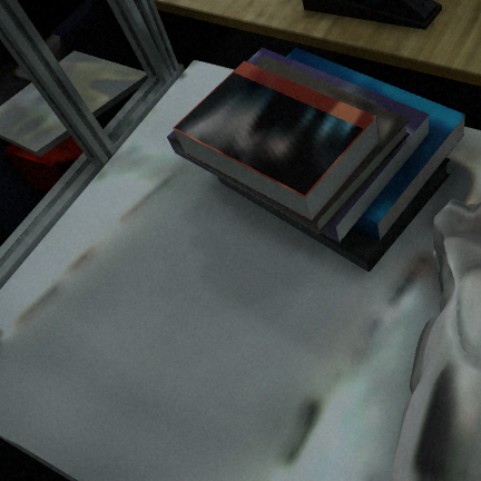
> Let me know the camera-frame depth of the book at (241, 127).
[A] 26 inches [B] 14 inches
[A] 26 inches
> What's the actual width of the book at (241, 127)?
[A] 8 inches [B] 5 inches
[B] 5 inches
